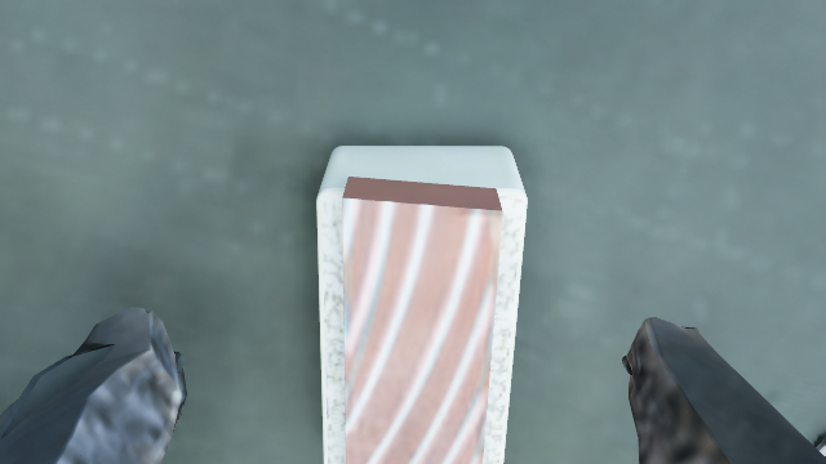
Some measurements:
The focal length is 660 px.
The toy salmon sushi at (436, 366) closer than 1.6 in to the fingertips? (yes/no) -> Yes
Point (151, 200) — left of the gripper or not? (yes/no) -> Yes
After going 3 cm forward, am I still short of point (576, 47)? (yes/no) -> Yes
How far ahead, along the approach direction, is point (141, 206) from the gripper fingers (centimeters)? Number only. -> 4.3
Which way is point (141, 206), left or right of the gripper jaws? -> left
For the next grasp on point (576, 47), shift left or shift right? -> right
